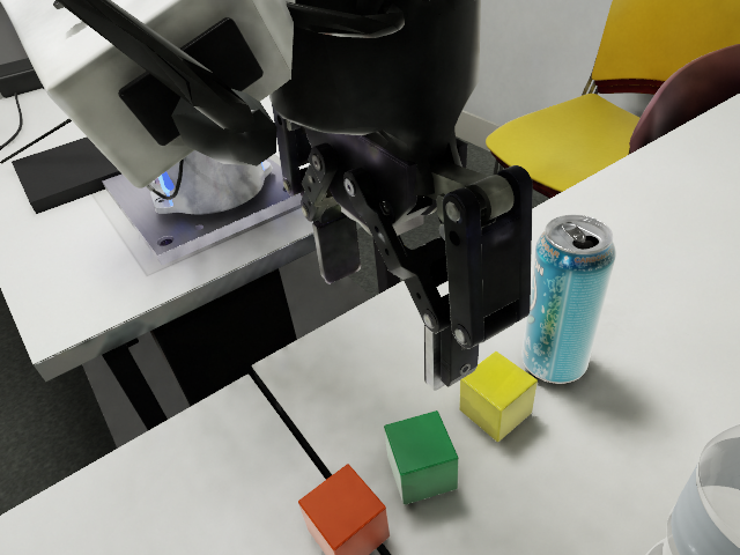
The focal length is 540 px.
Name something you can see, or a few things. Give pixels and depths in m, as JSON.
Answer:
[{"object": "blue can", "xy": [565, 283], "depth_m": 0.452}, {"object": "dark red chair", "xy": [650, 88], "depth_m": 1.524}, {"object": "yellow cube", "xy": [489, 386], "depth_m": 0.485}, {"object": "green cube", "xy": [417, 470], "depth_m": 0.430}, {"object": "red cube", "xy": [335, 522], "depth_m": 0.403}]

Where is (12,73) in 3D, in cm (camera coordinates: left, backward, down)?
(85.3, -128.6, -48.7)

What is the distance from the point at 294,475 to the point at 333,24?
44.4 cm

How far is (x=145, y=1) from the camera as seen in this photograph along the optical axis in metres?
0.09

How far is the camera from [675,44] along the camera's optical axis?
1.39 meters

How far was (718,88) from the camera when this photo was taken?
1.05 m

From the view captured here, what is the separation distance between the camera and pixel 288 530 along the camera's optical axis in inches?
17.84

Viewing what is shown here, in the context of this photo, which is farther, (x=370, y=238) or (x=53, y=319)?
(x=370, y=238)

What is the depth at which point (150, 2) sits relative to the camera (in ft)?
0.28

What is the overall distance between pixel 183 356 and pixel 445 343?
2.056ft

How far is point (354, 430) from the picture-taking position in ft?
1.71

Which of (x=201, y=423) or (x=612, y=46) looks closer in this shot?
(x=201, y=423)

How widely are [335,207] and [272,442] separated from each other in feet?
1.07

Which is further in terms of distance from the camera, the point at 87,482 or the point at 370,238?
the point at 370,238

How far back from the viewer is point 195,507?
0.48 meters

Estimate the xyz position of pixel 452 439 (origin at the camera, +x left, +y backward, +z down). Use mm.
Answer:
(-77, -504, 152)

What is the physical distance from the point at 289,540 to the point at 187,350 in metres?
0.38

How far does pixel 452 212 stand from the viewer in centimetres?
15.9
